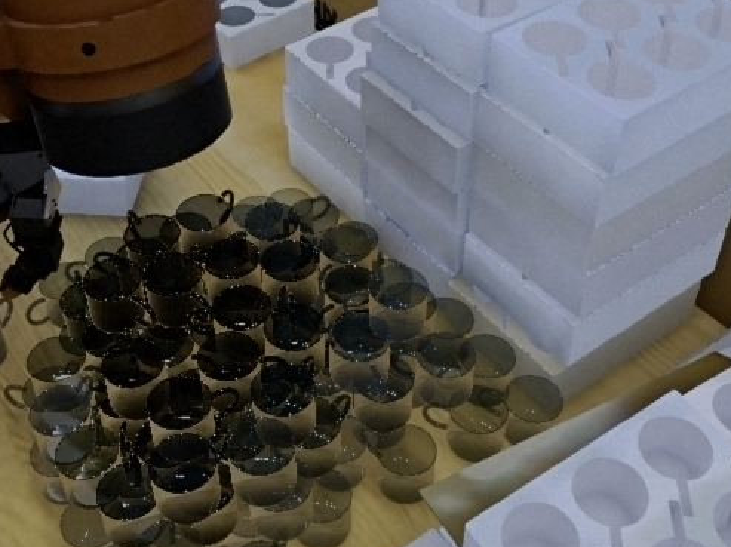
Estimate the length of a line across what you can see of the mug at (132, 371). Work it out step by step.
Real size ≈ 6.7 cm
Edge pixels: (114, 412), (147, 339)
Size in the image = sqrt((147 - 114)^2 + (412 - 339)^2) = 80 px
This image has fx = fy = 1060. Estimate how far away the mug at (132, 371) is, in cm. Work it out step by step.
Distance = focal length * real size / size in the image = 1060 * 6.7 / 80 = 88.8 cm
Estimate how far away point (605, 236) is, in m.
0.917
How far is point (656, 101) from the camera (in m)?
0.839
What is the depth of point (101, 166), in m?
0.622
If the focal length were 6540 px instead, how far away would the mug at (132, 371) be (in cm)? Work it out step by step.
Distance = focal length * real size / size in the image = 6540 * 6.7 / 80 = 547.7 cm
